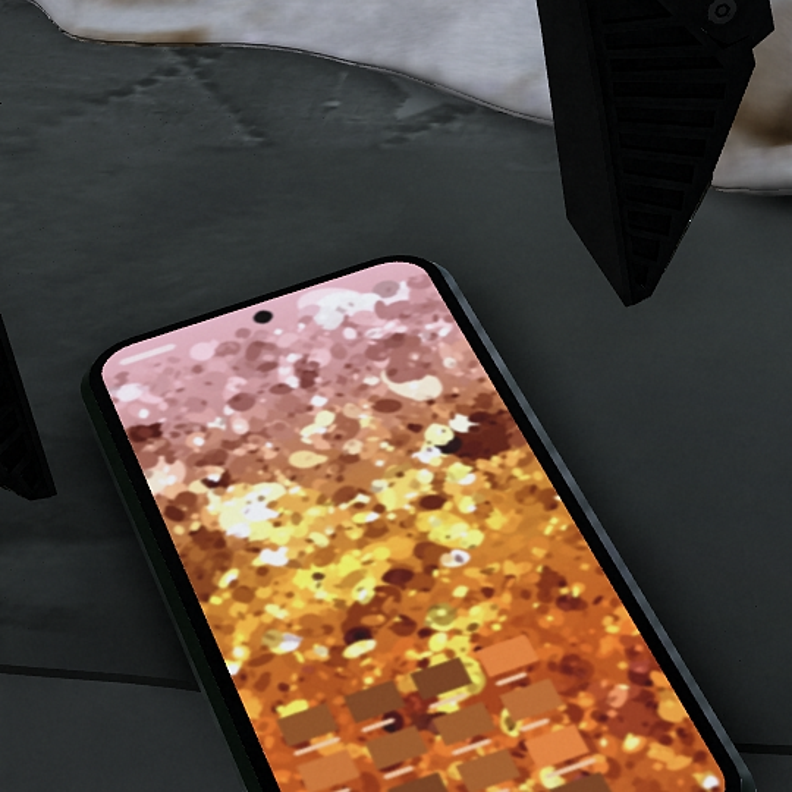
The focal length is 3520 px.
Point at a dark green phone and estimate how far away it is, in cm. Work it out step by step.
Location: (415, 568)
Edge pixels: (192, 669), (587, 503)
Size in the image = √((587 - 192)² + (669 - 503)²) = 428 px
Actual size ≈ 6.7 cm
Depth = focal length × actual size / size in the image = 3520 × 6.7 / 428 = 55.1 cm
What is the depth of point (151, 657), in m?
0.55
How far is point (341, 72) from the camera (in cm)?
68.2
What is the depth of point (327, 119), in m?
0.67
